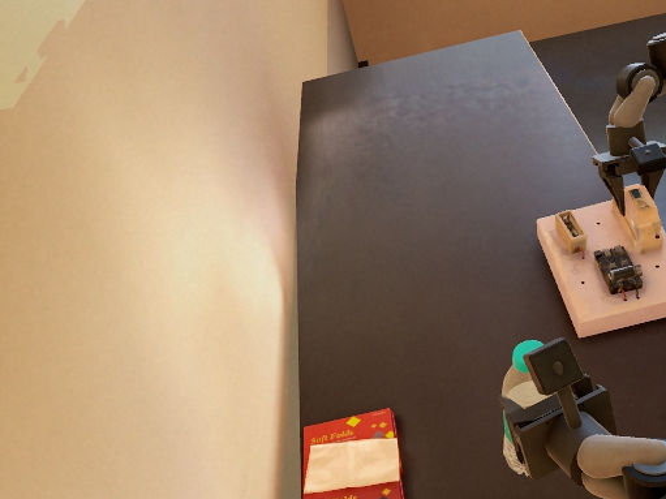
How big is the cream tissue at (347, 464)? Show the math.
Actual size ~ 13.0 cm
Edges: (307, 469), (398, 458)
Apparent size = sqrt((398 - 307)**2 + (469 - 458)**2) = 92 px
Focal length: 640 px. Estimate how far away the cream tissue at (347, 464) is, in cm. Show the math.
Depth = focal length * actual size / apparent size = 640 * 13.0 / 92 = 90.4 cm
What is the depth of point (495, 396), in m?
0.963
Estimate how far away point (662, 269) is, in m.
1.010
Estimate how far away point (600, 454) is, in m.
0.565
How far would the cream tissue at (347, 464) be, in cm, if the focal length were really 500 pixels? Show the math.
Depth = focal length * actual size / apparent size = 500 * 13.0 / 92 = 70.7 cm
